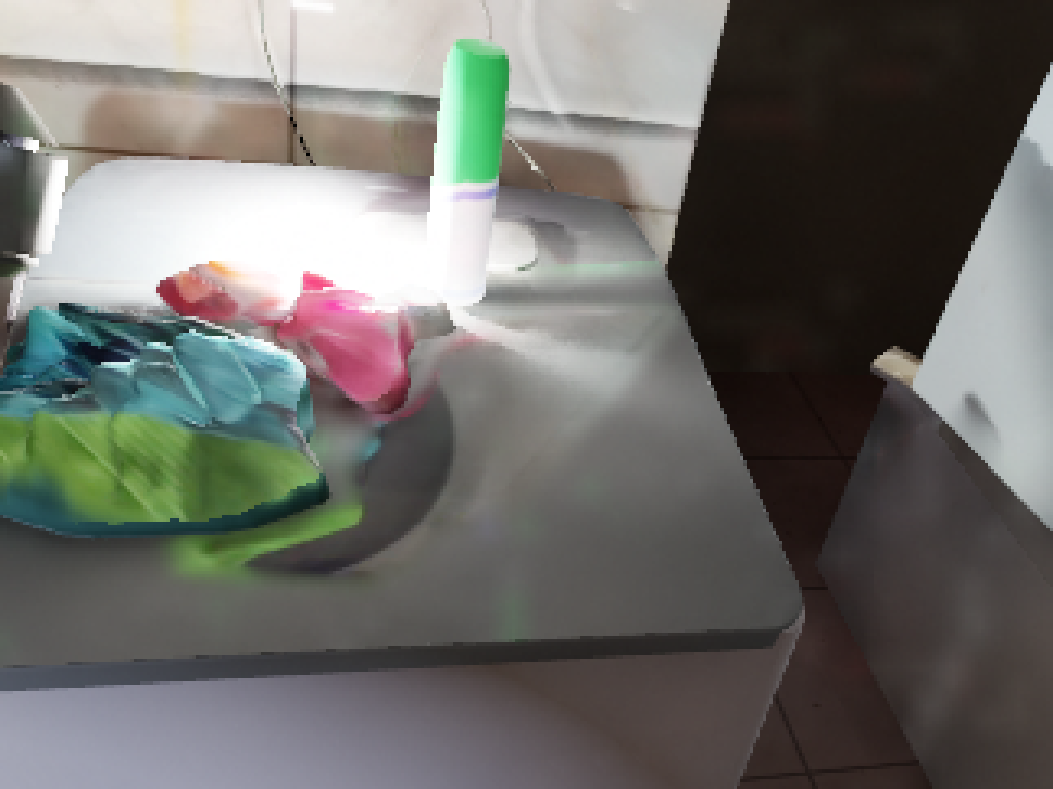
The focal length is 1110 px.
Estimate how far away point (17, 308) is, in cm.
92.3
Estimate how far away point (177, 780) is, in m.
0.788
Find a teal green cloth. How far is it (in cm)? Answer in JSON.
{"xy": [177, 438], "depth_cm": 78.9}
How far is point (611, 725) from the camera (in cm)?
87.4
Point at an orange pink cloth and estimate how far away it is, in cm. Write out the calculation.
Location: (262, 298)
Edge pixels: (171, 273), (292, 314)
Apparent size = √((292 − 171)² + (314 − 273)²) = 128 px
Real size ≈ 11.0 cm
Depth = focal length × real size / apparent size = 1110 × 11.0 / 128 = 95.4 cm
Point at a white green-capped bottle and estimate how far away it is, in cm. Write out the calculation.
Location: (454, 229)
Edge pixels: (453, 306), (480, 39)
Apparent size = √((480 − 453)² + (306 − 39)²) = 268 px
Real size ≈ 24.2 cm
Depth = focal length × real size / apparent size = 1110 × 24.2 / 268 = 100.2 cm
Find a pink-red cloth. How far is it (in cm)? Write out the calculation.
Location: (314, 334)
Edge pixels: (290, 317), (407, 368)
Apparent size = √((407 − 290)² + (368 − 317)²) = 128 px
Real size ≈ 10.4 cm
Depth = focal length × real size / apparent size = 1110 × 10.4 / 128 = 90.2 cm
